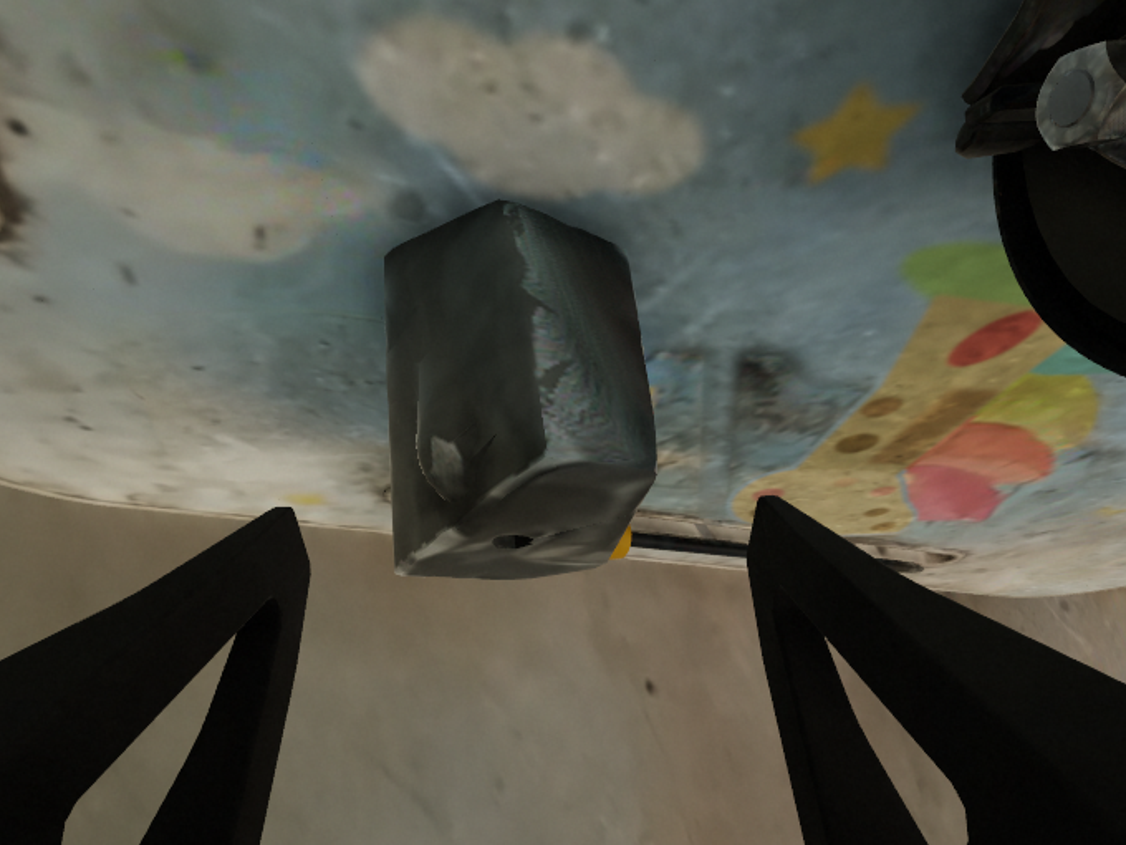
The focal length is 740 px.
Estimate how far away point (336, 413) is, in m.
0.224
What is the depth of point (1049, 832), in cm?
5.4
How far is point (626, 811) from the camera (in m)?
0.318
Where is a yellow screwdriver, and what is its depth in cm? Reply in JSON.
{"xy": [678, 542], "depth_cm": 31.7}
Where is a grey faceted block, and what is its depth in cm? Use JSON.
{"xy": [510, 342], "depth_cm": 13.3}
